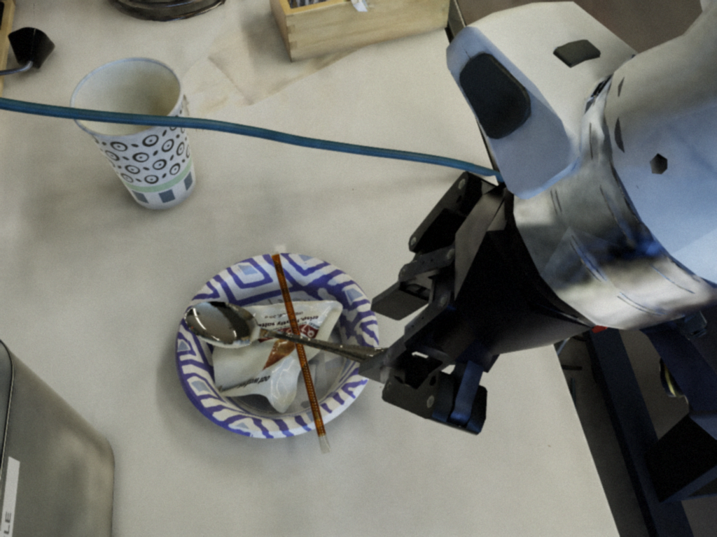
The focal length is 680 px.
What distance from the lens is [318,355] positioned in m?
0.534

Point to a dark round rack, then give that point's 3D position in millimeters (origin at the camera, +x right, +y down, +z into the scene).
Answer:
(204,10), at (-170, -286, 757)

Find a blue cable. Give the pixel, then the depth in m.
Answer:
(31,108), 0.474 m

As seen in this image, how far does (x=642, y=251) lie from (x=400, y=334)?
0.349 meters

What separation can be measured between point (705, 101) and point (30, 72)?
2.318ft

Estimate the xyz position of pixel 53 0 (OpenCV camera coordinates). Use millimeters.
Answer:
(-346, -305, 776)

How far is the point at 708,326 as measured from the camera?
0.892 ft

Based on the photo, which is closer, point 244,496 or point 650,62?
point 650,62

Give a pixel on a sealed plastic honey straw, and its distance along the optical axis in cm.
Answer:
[308,381], 48.4 cm

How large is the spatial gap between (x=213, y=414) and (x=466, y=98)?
1.029 ft

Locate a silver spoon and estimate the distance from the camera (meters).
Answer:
(219, 317), 0.523 meters

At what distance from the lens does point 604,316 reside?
24.0cm

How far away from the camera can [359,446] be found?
501 millimetres

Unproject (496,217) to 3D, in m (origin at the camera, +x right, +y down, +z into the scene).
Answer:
(0.054, -0.020, 0.267)

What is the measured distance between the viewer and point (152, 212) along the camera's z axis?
61.6 cm

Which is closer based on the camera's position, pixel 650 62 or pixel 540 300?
pixel 650 62

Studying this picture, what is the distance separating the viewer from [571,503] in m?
0.477

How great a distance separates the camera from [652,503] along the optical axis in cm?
121.2

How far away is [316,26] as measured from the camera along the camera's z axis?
0.684 meters

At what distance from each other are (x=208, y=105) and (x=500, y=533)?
18.72 inches

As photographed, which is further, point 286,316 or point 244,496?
point 286,316
